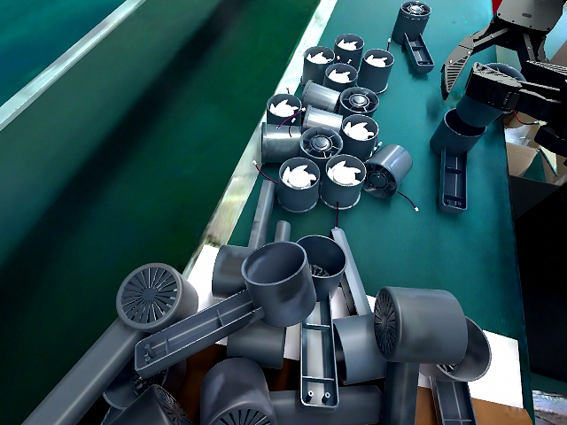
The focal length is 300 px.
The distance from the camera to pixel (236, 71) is 60.4 centimetres.
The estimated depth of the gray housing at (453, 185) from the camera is 44.2 centimetres.
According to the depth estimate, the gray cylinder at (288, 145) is 43.1 centimetres from the camera.
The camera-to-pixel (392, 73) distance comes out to 59.5 centimetres.
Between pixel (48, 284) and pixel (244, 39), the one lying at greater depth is pixel (244, 39).
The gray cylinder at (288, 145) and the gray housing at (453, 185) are 24.7 centimetres apart.
